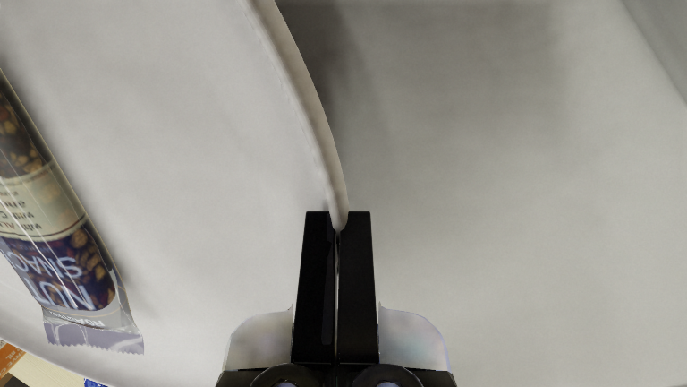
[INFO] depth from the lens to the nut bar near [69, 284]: 0.14 m
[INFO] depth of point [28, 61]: 0.10 m
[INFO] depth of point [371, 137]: 0.15 m
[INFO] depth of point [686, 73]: 0.10 m
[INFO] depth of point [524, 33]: 0.11 m
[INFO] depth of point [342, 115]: 0.14 m
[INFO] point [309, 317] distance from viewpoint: 0.07 m
